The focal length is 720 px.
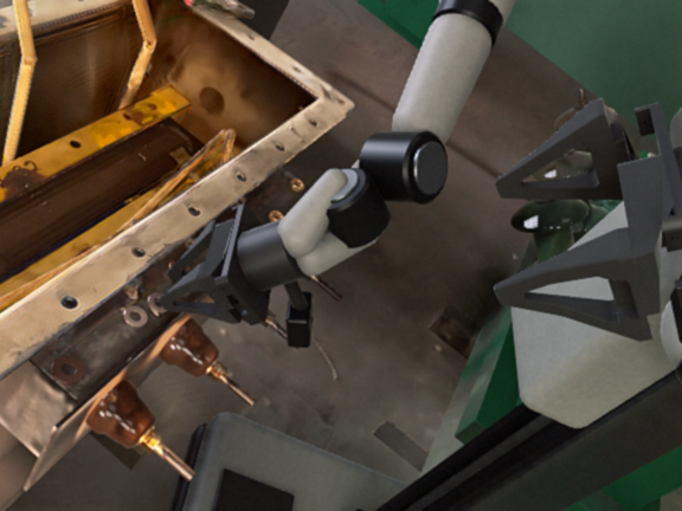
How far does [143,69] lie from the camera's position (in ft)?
3.32

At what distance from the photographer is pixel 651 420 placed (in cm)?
84.3

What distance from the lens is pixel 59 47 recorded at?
89.4 cm

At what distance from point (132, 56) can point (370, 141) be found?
585mm

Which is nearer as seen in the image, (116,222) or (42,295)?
(42,295)

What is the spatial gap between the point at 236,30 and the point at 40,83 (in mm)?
283

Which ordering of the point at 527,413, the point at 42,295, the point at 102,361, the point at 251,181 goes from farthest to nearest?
the point at 527,413 → the point at 251,181 → the point at 102,361 → the point at 42,295

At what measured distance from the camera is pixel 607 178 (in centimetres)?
45.4

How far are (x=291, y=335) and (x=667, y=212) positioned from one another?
409 mm

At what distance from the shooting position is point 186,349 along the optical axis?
72.9 centimetres

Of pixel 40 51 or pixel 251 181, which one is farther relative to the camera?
pixel 40 51

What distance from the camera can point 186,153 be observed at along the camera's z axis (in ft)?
3.31

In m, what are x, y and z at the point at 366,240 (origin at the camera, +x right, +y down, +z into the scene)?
(0.022, -0.013, 0.633)

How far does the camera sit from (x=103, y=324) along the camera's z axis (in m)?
0.65

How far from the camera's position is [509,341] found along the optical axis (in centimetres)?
161.4

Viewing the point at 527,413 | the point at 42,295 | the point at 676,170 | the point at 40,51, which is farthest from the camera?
the point at 527,413

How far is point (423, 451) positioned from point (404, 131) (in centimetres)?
128.5

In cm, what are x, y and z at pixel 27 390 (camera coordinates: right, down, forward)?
(-27.8, 12.0, 62.3)

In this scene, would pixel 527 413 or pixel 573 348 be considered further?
pixel 527 413

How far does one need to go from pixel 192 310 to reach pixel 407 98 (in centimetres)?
27.9

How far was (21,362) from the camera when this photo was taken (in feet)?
1.76

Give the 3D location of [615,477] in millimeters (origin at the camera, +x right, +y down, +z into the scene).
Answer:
(347, 281, 929)

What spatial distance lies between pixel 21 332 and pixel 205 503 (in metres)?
0.80
